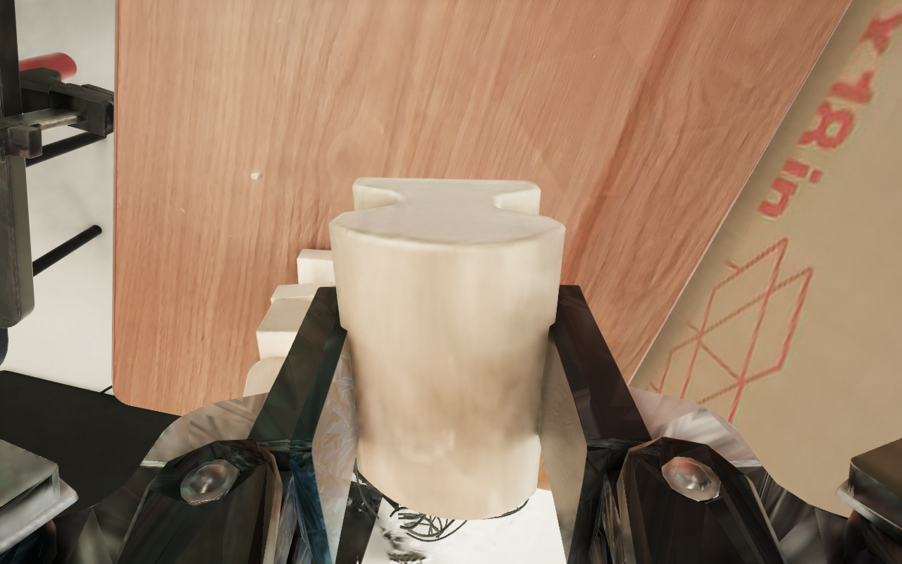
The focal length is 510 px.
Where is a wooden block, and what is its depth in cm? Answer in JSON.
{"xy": [409, 292], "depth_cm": 6.5}
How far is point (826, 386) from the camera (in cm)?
25.7
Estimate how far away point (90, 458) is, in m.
1.109
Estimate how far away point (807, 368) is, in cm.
26.7
